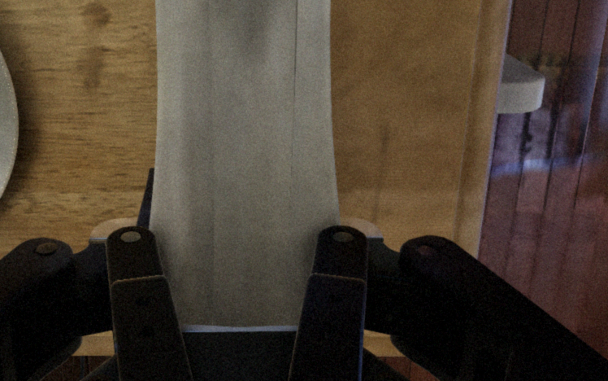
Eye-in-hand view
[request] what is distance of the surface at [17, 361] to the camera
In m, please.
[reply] 0.151 meters, roughly.
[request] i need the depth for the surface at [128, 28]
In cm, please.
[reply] The depth is 32.2 centimeters.
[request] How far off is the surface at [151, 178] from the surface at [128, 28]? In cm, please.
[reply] About 15.7 centimeters.
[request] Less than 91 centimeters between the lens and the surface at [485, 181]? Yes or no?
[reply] Yes
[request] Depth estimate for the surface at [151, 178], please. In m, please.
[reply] The depth is 0.191 meters.
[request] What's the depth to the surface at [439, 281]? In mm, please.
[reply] The depth is 152 millimeters.
